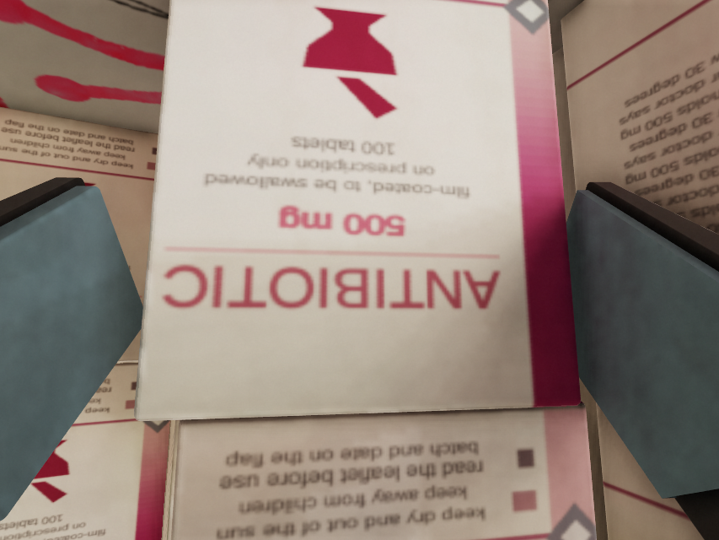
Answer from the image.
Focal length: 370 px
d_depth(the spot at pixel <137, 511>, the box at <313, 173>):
3.1 in.
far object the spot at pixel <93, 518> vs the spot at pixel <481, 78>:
The spot at pixel <93, 518>.
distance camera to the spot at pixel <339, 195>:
2.4 in.
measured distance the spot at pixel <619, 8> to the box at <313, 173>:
3.2 in.
